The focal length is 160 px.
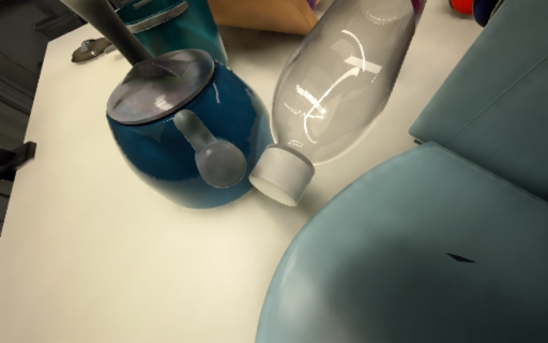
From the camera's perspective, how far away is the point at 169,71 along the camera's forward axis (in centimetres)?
9.0

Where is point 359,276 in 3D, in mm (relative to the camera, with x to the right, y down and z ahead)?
(32, 40, 61)

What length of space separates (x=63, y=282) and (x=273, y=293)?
0.607 ft

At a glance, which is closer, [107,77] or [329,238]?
[329,238]

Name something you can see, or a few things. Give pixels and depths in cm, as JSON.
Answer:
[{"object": "clear plastic bottle", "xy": [363, 68], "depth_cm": 8.0}]

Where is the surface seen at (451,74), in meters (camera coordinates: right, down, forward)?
(0.071, -0.039, 0.065)

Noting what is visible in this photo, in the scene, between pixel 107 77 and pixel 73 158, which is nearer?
pixel 73 158

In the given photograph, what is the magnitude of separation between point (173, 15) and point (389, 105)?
21.9 cm

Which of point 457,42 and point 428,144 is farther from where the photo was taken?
point 457,42

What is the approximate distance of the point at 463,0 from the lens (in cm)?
18.2

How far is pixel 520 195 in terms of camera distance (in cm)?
6.4

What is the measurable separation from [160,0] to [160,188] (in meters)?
0.28

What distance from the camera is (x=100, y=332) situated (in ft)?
0.35

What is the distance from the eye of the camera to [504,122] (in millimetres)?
60

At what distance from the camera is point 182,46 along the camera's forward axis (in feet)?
0.60

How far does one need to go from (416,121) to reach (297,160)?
0.07m

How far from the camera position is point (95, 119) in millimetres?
247

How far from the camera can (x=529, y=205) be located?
2.43 inches
